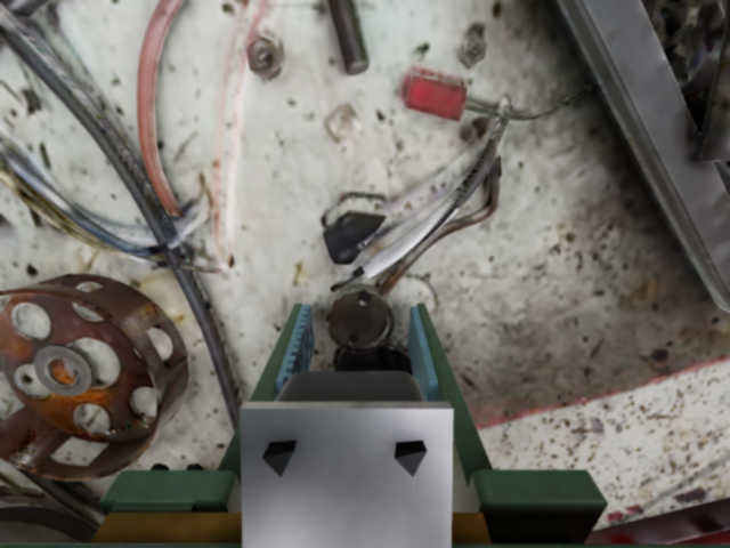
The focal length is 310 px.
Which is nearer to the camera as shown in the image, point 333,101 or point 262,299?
point 333,101

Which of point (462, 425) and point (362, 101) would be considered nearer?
point (462, 425)

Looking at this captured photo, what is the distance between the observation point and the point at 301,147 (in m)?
0.140

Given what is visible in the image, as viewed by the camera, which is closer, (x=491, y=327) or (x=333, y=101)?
(x=333, y=101)

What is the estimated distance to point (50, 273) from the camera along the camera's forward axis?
15.5 centimetres

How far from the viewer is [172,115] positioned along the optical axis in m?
0.137

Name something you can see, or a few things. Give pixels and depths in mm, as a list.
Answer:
- long dark cable [153,204]: 139 mm
- shiny curved lever [435,217]: 127 mm
- rusty holed disc [45,420]: 173 mm
- short dark cylinder [363,322]: 150 mm
- steel washer [66,354]: 161 mm

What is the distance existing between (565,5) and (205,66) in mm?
146

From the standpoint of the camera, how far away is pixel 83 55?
0.432 feet

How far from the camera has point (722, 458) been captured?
181mm

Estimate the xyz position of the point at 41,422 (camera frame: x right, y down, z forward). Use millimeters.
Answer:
(-177, 81, 171)

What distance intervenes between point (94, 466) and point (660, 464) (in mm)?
312

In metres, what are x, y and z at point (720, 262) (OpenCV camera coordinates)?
(0.125, -0.004, 0.111)

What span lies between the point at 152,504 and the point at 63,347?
14.8cm

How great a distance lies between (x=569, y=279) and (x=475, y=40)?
0.115 meters

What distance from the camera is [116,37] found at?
130mm

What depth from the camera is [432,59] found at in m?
0.131

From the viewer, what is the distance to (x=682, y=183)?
104 millimetres
